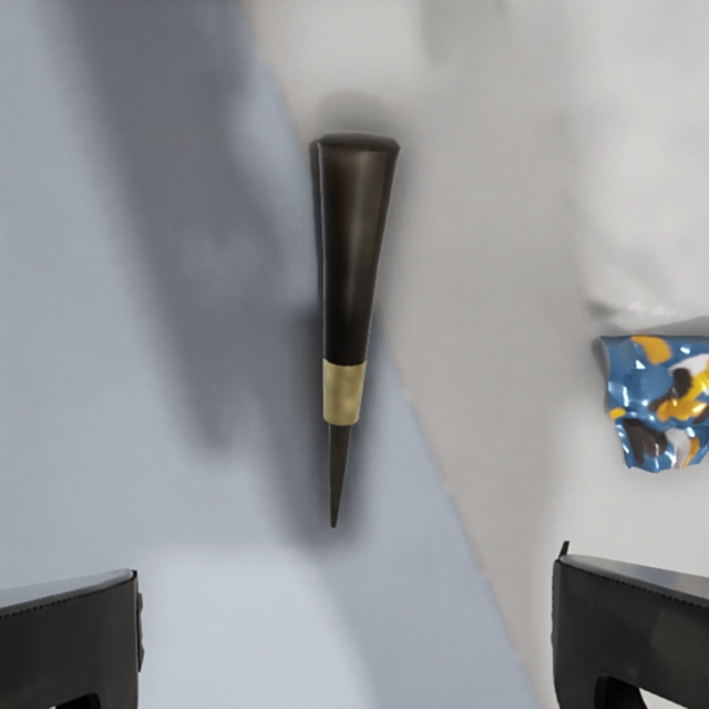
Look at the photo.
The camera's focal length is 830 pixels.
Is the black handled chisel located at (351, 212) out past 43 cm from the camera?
no
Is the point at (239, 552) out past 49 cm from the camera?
no
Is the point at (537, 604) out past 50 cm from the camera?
no
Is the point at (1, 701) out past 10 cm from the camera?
no
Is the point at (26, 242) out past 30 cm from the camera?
no
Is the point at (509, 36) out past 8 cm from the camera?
yes
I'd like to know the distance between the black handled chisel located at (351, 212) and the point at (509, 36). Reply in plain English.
The straight-line distance between the black handled chisel located at (351, 212) and the point at (509, 36) is 5.2 cm.
